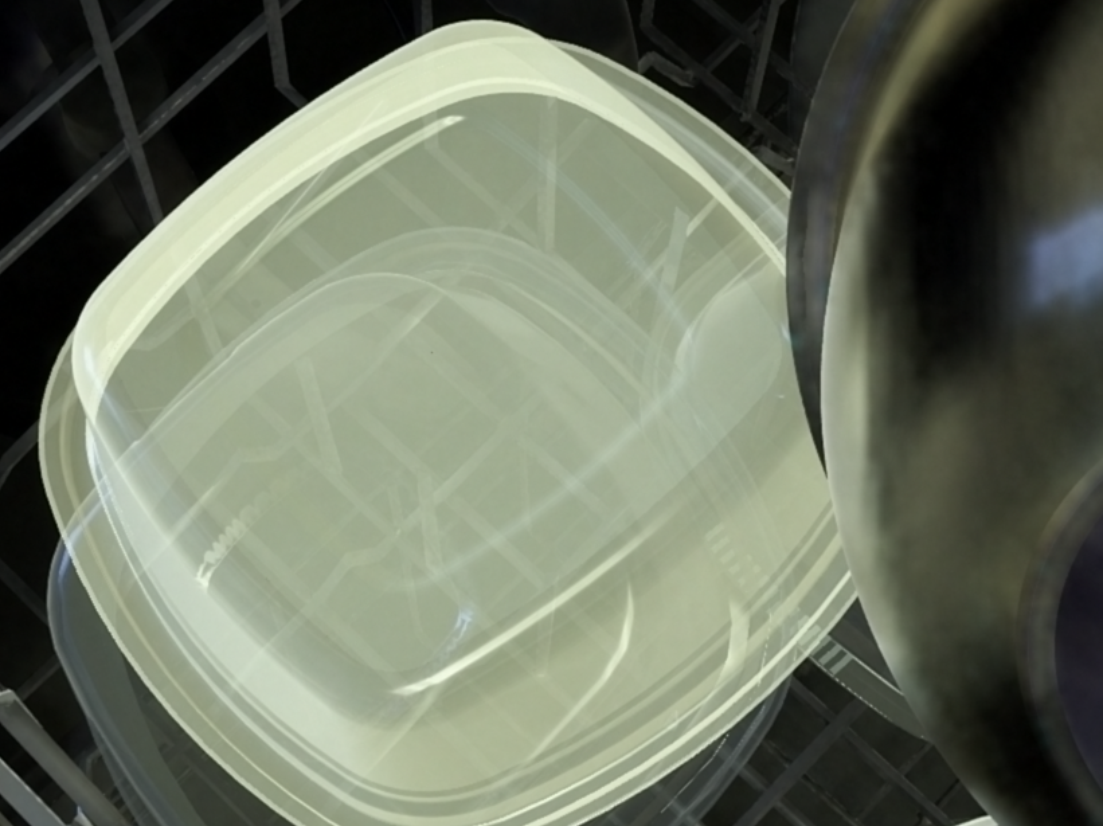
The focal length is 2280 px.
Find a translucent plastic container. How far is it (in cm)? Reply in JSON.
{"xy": [199, 490], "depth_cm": 47.8}
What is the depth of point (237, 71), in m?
1.11
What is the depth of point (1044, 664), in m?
0.27
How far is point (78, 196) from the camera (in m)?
0.61
